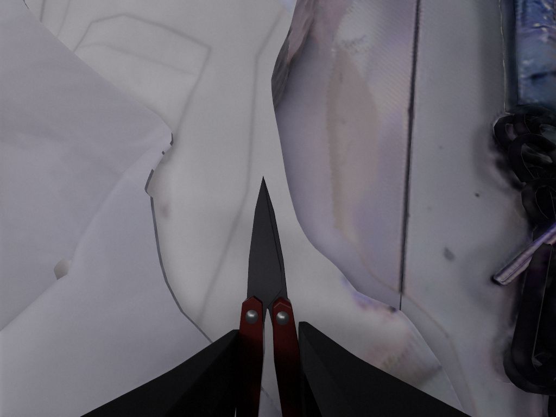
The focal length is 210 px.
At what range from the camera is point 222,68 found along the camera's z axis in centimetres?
18.6

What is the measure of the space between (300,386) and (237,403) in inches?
0.76

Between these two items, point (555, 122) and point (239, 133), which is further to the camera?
point (555, 122)

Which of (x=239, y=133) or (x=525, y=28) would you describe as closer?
(x=239, y=133)

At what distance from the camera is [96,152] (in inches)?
5.23

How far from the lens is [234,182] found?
7.02 inches

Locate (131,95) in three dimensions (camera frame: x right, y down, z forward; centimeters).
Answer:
(-11.3, -8.7, 16.0)

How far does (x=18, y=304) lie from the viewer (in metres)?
0.129

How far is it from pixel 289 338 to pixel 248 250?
0.105 m

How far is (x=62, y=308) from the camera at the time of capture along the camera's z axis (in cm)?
12.5

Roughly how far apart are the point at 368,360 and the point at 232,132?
22.7 cm

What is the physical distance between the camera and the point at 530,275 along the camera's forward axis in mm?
211

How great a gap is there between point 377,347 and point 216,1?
33.9 cm

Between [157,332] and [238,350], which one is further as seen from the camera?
[157,332]

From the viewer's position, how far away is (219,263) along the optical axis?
0.155m

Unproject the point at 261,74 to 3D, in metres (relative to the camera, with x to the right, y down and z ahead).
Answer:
(-0.016, -0.132, 0.205)

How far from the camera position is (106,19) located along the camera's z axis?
0.180 m
